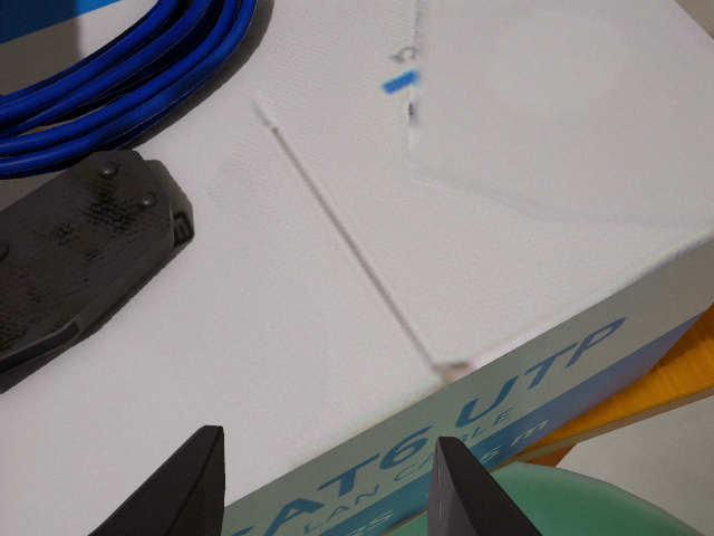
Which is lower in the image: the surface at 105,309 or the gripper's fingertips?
the gripper's fingertips
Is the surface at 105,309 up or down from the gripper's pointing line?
down
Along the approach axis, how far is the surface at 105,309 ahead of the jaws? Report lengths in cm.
16.1 centimetres
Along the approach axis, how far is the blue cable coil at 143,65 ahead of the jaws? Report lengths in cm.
23.8 centimetres
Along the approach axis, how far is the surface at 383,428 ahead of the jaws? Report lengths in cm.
14.0 centimetres
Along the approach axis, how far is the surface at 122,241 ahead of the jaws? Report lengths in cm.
17.5 centimetres
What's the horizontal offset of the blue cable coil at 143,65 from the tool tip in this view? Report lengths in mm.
81 millimetres left
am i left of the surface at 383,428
yep
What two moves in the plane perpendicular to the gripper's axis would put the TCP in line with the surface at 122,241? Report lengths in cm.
8.0 centimetres left, then 5.6 centimetres down
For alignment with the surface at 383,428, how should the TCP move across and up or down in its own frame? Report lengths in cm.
1.3 centimetres right, then 11.3 centimetres down
